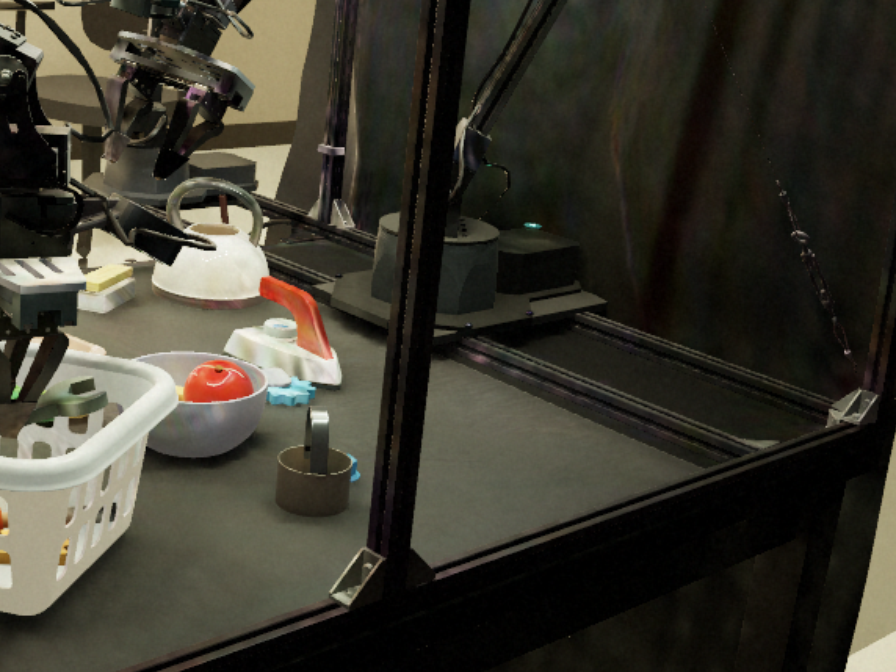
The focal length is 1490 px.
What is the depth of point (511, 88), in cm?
145.7
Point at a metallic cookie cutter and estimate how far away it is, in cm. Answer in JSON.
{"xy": [326, 484], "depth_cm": 107.0}
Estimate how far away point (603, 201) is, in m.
1.588
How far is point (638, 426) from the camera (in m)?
1.313
